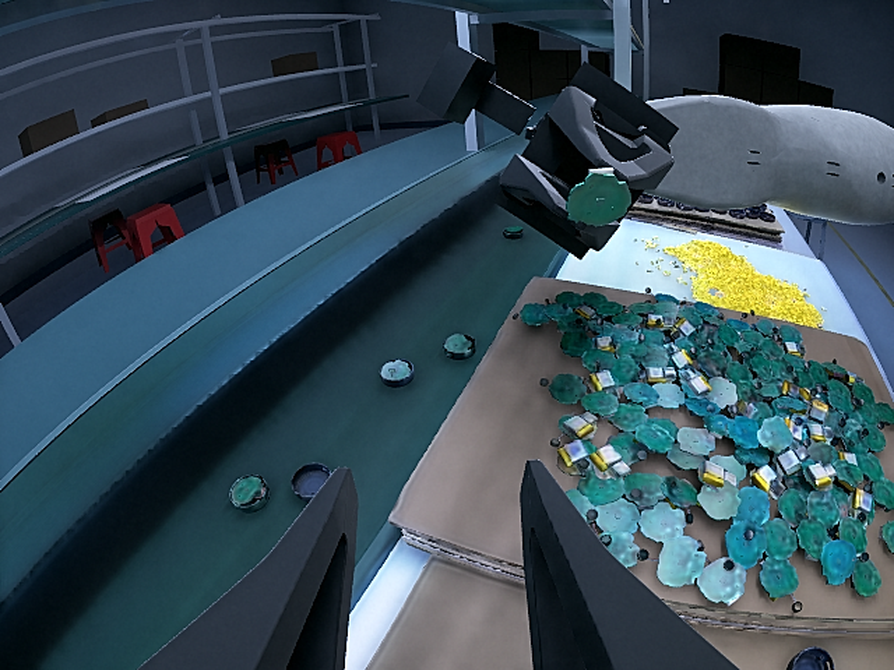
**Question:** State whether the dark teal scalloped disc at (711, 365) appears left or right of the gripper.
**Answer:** right

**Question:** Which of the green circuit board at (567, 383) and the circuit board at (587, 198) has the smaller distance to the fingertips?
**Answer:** Closer one's the circuit board.

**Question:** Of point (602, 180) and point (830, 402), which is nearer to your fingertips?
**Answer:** The closer one is point (602, 180).

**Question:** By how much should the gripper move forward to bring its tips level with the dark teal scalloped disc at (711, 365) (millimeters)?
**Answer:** 156 millimetres ahead.

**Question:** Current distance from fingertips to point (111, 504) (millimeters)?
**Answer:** About 339 millimetres.

